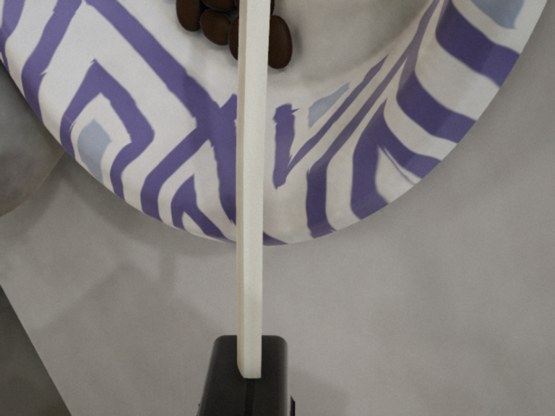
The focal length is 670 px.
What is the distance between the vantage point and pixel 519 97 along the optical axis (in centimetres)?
11.9

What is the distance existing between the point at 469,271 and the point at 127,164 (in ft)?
0.249

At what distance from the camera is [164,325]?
0.230 metres

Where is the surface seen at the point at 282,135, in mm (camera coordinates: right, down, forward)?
(1, -14, 132)

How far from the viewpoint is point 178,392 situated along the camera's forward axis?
24.1cm

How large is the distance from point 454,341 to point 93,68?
10.4 centimetres

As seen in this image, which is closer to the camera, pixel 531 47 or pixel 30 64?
pixel 531 47

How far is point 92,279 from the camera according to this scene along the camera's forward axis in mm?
253

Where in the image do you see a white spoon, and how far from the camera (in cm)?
[253, 131], 9.4 cm

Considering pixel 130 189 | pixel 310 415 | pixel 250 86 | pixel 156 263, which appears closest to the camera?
pixel 250 86

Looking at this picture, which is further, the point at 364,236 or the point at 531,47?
the point at 364,236

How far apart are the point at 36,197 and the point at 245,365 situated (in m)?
0.186

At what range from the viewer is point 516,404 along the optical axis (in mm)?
144

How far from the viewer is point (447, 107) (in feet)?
0.288

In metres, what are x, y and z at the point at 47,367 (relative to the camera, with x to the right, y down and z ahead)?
(-0.109, 0.076, 0.317)

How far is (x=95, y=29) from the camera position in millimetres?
162

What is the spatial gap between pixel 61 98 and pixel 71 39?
0.016 m

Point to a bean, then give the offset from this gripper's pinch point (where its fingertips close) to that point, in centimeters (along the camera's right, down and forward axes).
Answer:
[220,29], offset (-0.9, -7.3, 3.1)

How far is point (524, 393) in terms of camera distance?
0.464 ft
